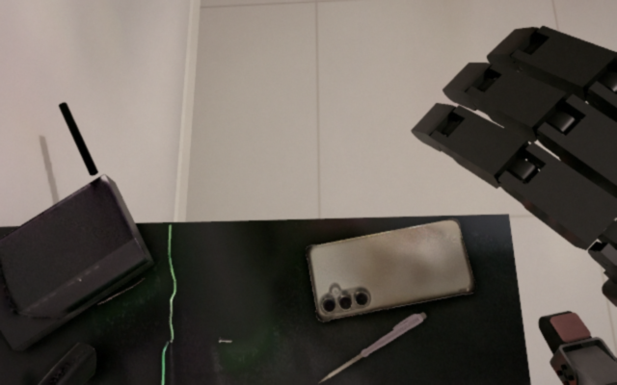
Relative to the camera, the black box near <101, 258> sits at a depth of 586 mm.
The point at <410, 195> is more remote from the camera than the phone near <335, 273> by 888 mm.
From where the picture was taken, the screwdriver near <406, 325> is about 566 mm away.
